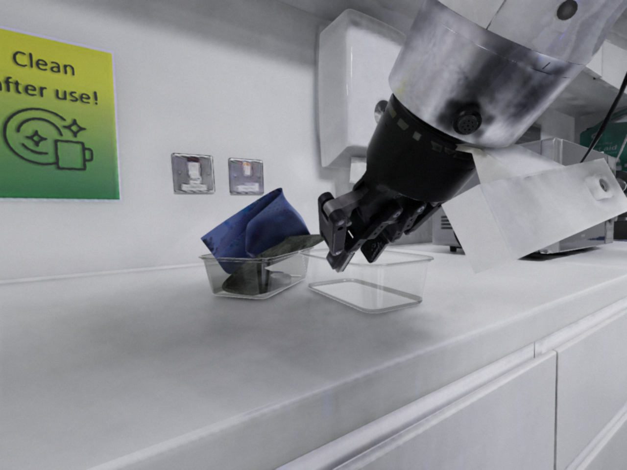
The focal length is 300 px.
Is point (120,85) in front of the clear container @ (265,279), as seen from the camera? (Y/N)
N
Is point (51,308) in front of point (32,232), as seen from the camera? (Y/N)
Y
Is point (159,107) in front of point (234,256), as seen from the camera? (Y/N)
N
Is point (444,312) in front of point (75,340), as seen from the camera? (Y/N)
N
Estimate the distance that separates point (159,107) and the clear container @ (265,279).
roughly 49.8cm
